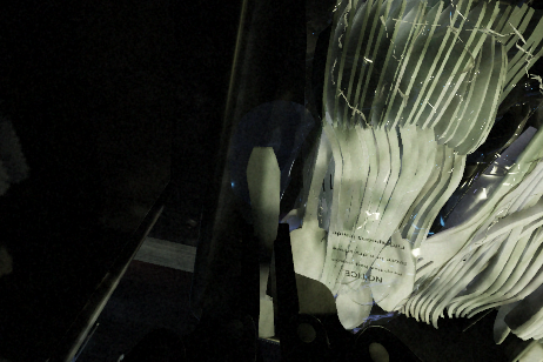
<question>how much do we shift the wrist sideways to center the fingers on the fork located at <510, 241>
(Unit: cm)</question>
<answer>14.1 centimetres right, more or less.</answer>
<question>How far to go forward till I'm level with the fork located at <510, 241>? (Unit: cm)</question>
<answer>The fork located at <510, 241>: 2.1 centimetres.</answer>
